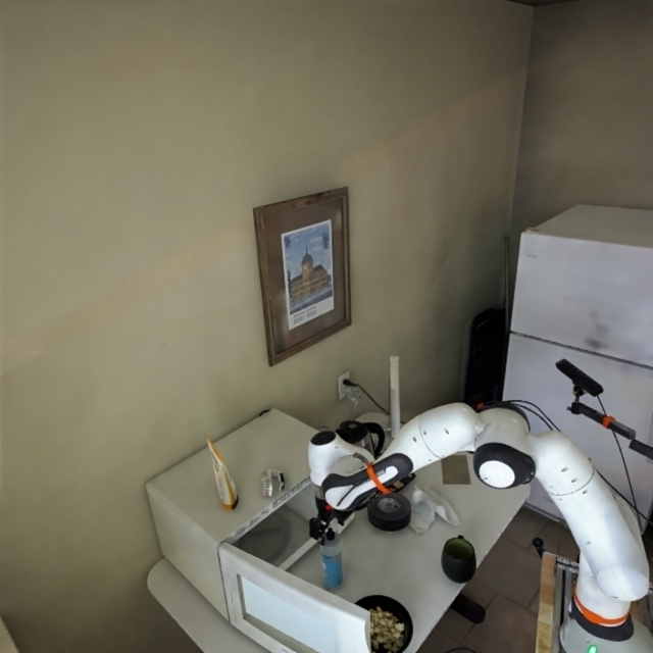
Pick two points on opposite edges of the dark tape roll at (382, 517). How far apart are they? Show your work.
Physical size ≈ 14.9 cm
Edge pixels: (367, 511), (411, 511)
Apparent size = 411 - 367 = 44 px
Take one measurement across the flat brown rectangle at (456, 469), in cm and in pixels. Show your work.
Physical size ≈ 10.6 cm
Edge pixels: (441, 471), (468, 469)
Apparent size = sqrt((468 - 441)^2 + (471 - 469)^2) = 27 px
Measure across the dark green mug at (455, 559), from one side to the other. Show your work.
Physical size ≈ 10.3 cm
Edge pixels: (440, 559), (476, 559)
Apparent size = 476 - 440 = 36 px
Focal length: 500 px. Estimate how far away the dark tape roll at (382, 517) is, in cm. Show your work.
Depth = focal length * physical size / apparent size = 500 * 14.9 / 44 = 169.3 cm
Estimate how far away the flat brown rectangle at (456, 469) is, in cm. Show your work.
Depth = focal length * physical size / apparent size = 500 * 10.6 / 27 = 196.3 cm
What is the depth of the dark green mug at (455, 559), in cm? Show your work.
Depth = focal length * physical size / apparent size = 500 * 10.3 / 36 = 143.1 cm
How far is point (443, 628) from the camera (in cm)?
217.2
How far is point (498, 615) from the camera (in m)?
2.211
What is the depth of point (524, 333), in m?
2.370
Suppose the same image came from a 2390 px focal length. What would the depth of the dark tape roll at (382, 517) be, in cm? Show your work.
Depth = focal length * physical size / apparent size = 2390 * 14.9 / 44 = 809.3 cm
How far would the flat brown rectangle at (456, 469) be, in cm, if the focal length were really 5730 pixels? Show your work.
Depth = focal length * physical size / apparent size = 5730 * 10.6 / 27 = 2249.6 cm
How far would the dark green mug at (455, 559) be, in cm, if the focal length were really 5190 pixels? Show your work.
Depth = focal length * physical size / apparent size = 5190 * 10.3 / 36 = 1484.9 cm
